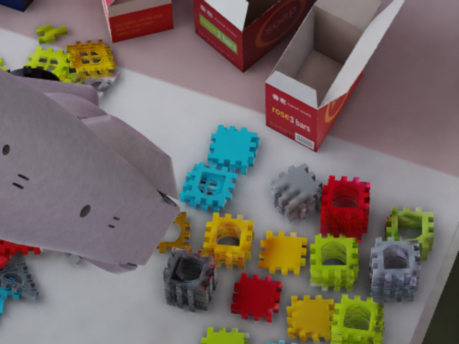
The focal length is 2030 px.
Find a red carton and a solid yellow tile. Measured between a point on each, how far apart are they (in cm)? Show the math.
Red carton: at (328, 56), depth ≈ 237.3 cm
Solid yellow tile: at (277, 251), depth ≈ 224.5 cm
Gap across the image ≈ 23.9 cm
Depth gap = 237.3 − 224.5 = 12.8 cm
Distance = √(gap across the image² + depth gap²) = √(23.9² + 12.8²) = 27.1 cm
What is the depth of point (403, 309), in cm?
221.0
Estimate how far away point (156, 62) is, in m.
2.383
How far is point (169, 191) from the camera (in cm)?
161.5
